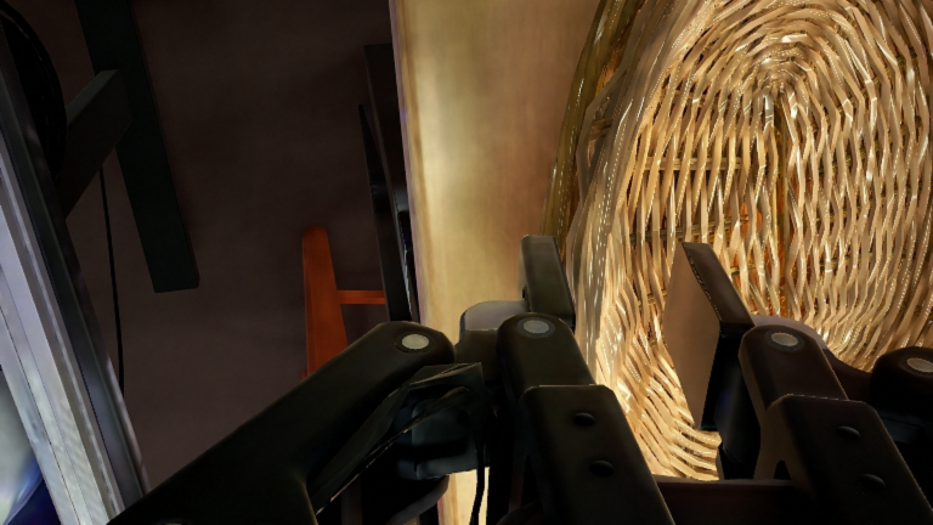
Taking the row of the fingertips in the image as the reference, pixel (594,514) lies below it.
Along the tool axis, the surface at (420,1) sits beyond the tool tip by 7.1cm.
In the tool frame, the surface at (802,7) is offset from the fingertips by 5.5cm to the right, 4.7cm up and 6.4cm forward.
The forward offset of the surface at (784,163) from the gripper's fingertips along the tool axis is 6.6cm.
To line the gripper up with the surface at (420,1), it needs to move 4.3cm to the left.
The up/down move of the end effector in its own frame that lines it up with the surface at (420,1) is 4.7cm up.
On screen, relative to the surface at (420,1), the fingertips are lower.
